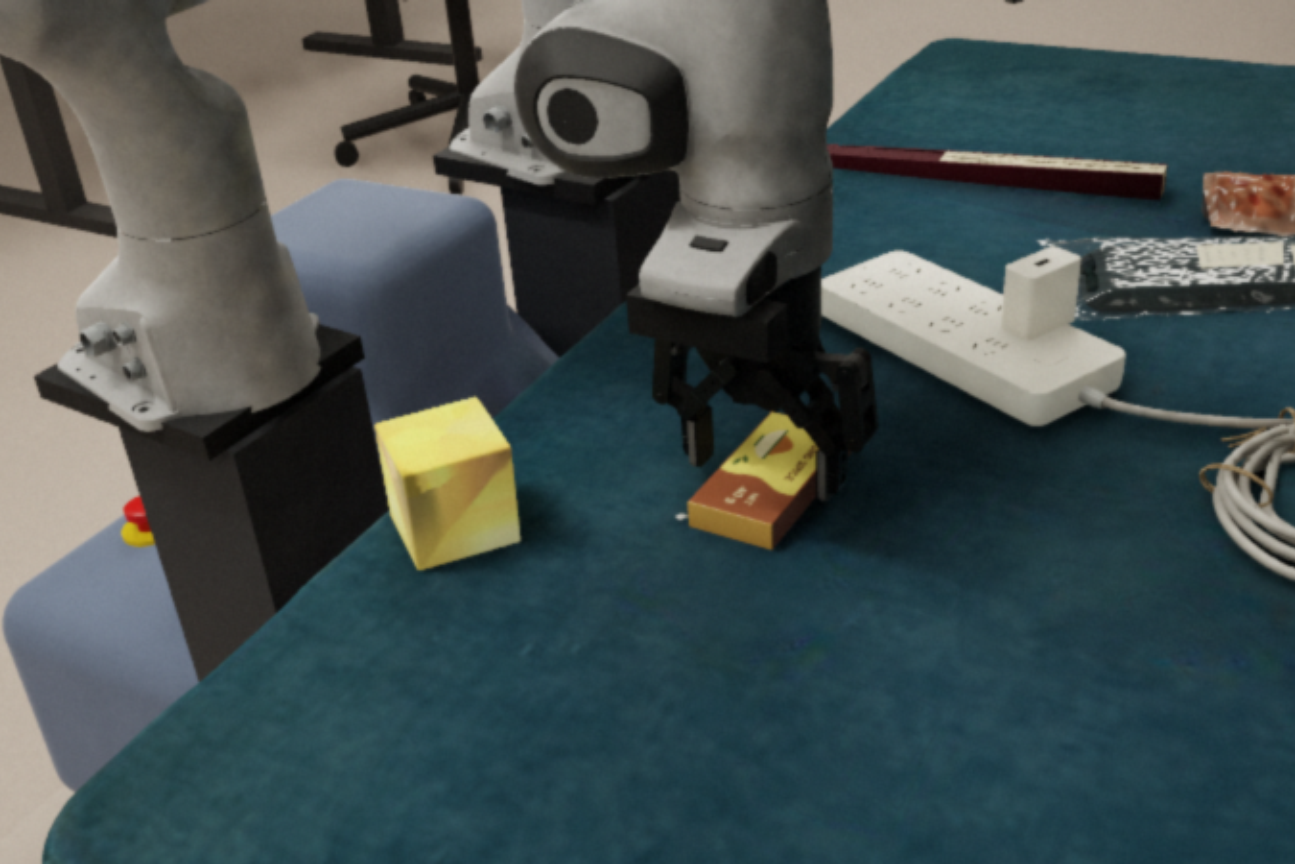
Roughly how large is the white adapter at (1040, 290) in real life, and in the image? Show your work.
True size ≈ 6.3 cm
Edges: (1037, 337), (1044, 249)
Size in the image = sqrt((1044 - 1037)^2 + (337 - 249)^2) = 88 px
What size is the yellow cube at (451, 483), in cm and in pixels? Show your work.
True size ≈ 9.8 cm
Edges: (431, 409), (470, 554)
Size in the image = sqrt((470 - 431)^2 + (554 - 409)^2) = 150 px
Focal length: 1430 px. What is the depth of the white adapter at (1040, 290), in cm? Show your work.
Distance = focal length * true size / size in the image = 1430 * 6.3 / 88 = 102.4 cm
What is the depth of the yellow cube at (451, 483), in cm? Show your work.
Distance = focal length * true size / size in the image = 1430 * 9.8 / 150 = 93.4 cm
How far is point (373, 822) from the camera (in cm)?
73.8
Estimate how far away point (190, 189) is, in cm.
99.6
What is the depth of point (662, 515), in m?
0.939
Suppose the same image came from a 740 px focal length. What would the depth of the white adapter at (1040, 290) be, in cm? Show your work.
Distance = focal length * true size / size in the image = 740 * 6.3 / 88 = 53.0 cm
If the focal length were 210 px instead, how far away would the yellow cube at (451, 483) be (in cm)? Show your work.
Distance = focal length * true size / size in the image = 210 * 9.8 / 150 = 13.7 cm
